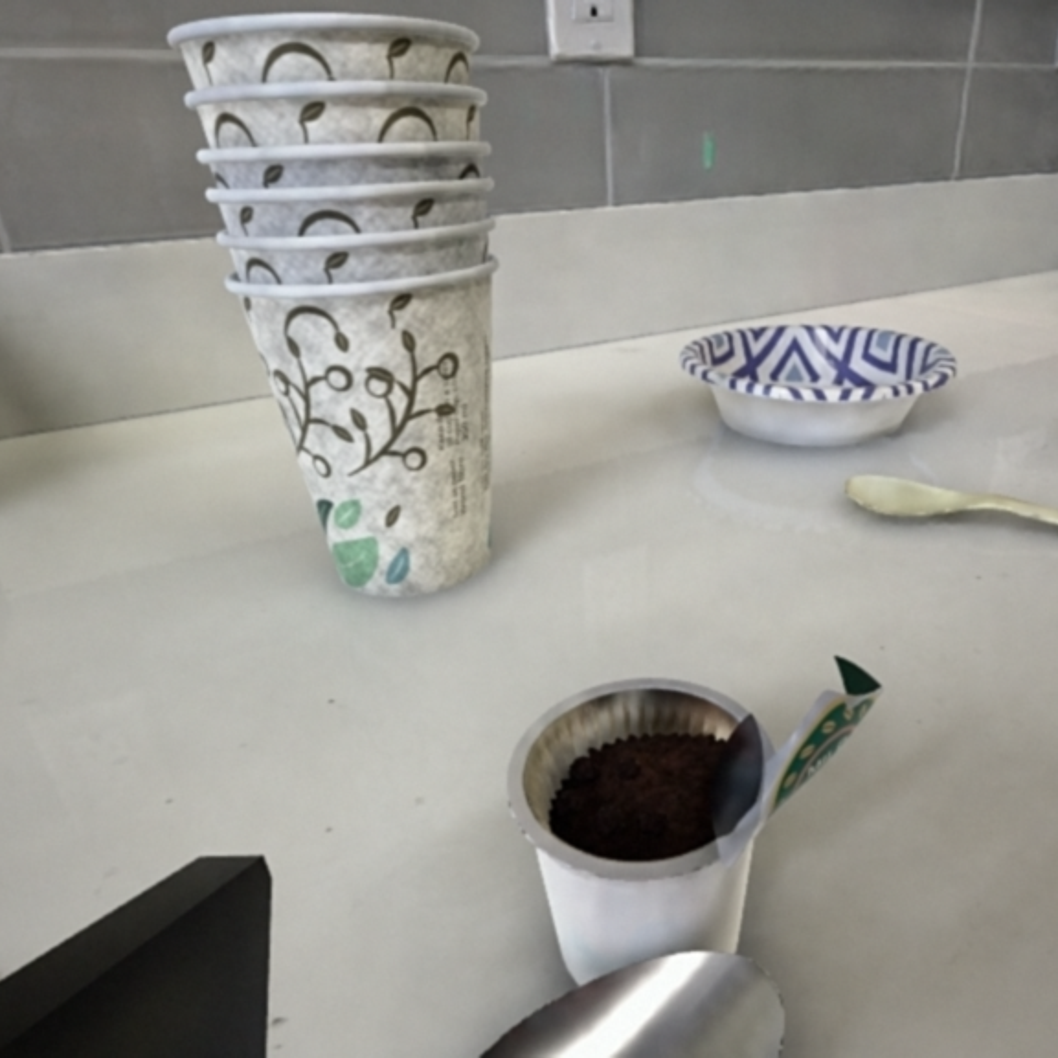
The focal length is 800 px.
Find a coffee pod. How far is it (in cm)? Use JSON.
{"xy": [695, 880], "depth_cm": 13.2}
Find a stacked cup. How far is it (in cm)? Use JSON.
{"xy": [460, 252], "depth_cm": 25.0}
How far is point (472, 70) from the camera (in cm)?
55.0
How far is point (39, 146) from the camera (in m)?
0.453
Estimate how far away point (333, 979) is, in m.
0.159
